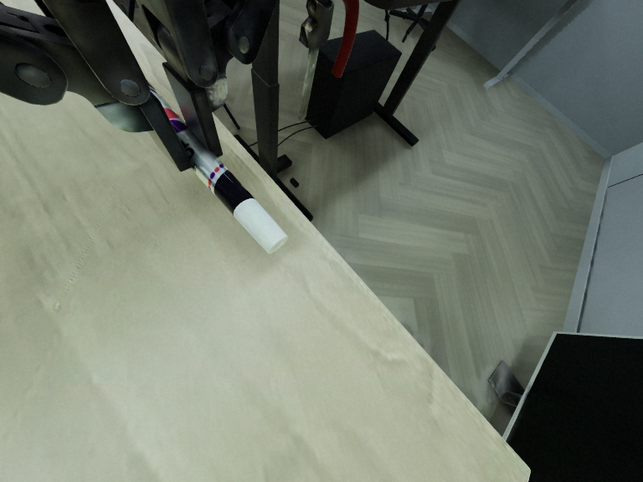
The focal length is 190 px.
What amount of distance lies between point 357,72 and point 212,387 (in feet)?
3.931

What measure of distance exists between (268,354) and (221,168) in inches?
4.16

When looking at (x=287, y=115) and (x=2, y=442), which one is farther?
(x=287, y=115)

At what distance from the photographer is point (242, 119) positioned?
1.061 m

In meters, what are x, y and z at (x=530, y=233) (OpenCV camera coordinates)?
(1.484, -0.051, 1.333)

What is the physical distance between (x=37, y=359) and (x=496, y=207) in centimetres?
188.9

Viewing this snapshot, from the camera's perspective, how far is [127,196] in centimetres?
11.9

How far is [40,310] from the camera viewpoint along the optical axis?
91 mm

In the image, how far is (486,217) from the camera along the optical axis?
127.8 cm

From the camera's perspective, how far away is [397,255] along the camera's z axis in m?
0.988

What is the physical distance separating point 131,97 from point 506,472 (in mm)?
267

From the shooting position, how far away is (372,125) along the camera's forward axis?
1.331 metres

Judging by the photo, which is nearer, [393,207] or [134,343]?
[134,343]

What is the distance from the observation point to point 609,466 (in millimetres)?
478

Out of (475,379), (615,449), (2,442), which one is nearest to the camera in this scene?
(2,442)

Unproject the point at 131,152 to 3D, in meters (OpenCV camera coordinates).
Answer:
(-0.131, -0.061, 0.130)

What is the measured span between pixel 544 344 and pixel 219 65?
168.7 cm

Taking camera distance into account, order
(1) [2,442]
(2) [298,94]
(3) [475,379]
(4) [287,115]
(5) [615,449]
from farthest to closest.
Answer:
1. (2) [298,94]
2. (4) [287,115]
3. (3) [475,379]
4. (5) [615,449]
5. (1) [2,442]

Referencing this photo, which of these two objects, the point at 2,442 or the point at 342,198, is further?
the point at 342,198

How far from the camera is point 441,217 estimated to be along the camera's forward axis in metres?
1.170

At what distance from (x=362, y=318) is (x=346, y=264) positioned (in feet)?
0.125

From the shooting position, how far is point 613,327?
3.060ft

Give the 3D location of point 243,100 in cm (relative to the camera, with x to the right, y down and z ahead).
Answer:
(-46.5, -83.2, 111.3)
